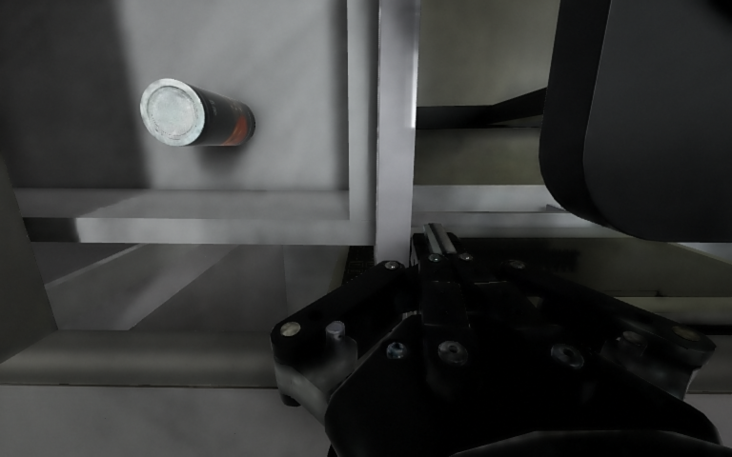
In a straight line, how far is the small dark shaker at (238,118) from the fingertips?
18.3 centimetres
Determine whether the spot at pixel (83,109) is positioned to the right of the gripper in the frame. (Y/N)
N
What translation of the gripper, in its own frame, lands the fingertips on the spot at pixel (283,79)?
left 11.5 centimetres, up 8.6 centimetres and forward 14.4 centimetres
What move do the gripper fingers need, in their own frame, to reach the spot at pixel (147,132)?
left 24.7 centimetres, up 4.1 centimetres and forward 13.6 centimetres
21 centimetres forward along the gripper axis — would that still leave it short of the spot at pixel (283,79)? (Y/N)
N
